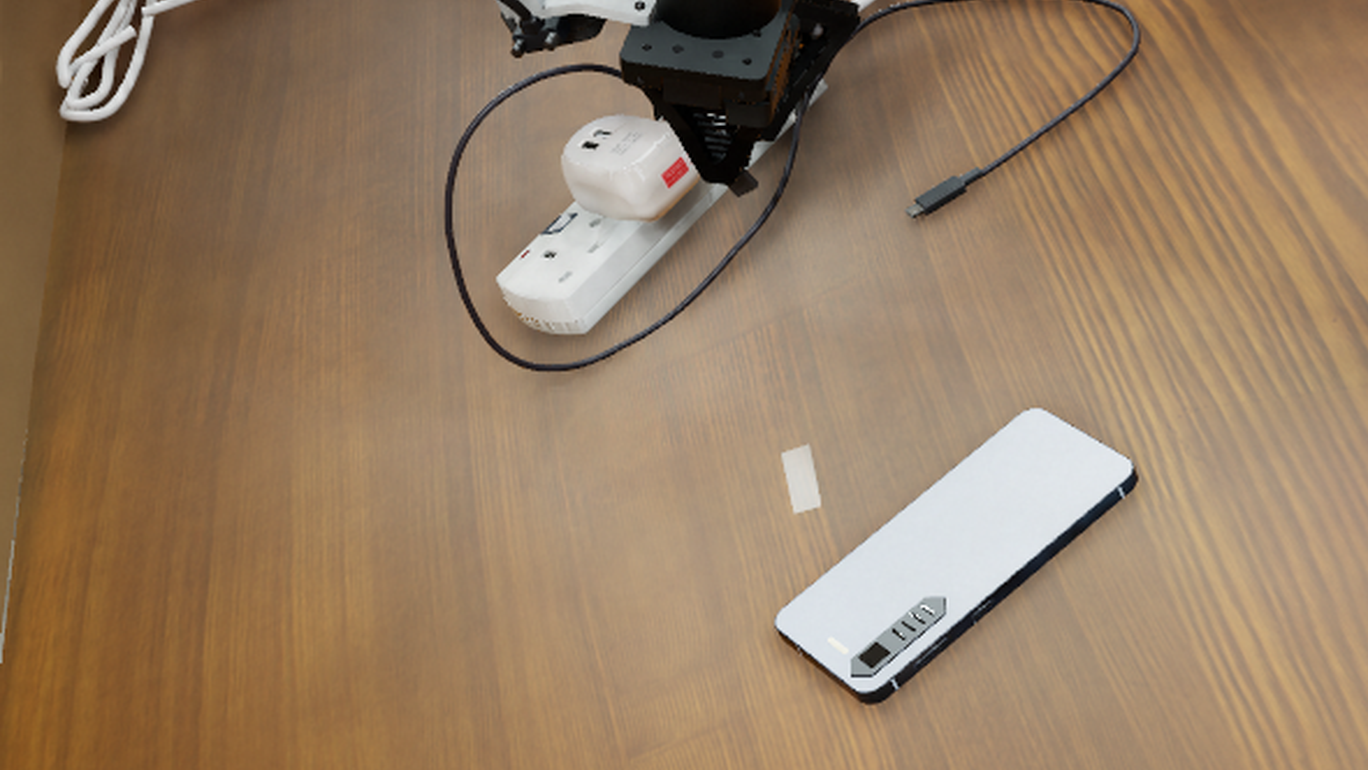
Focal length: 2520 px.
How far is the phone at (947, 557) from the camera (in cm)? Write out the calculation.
Real size ≈ 14.7 cm
Endpoints: (818, 667), (1091, 436)
Size in pixels = √((1091 − 818)² + (667 − 436)²) = 358 px
Depth = focal length × real size ÷ size in pixels = 2520 × 14.7 ÷ 358 = 103.5 cm
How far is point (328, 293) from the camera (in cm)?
134.0
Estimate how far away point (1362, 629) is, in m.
0.91
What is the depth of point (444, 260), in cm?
132.6
